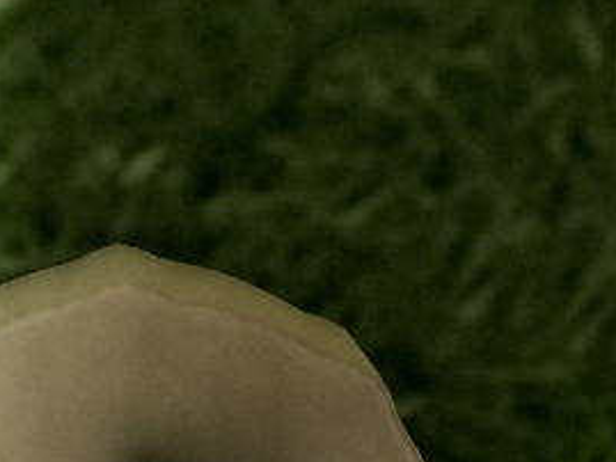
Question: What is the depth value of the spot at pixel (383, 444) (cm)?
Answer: Estimated at 12.4 cm.

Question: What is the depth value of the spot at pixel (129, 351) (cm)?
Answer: Estimated at 11.9 cm.

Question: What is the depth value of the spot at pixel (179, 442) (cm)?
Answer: Estimated at 12.1 cm.

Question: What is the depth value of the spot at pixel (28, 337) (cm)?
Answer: Estimated at 11.8 cm.

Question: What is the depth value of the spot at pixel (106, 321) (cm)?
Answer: Estimated at 11.8 cm.

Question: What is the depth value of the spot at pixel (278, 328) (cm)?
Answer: Estimated at 12.2 cm.

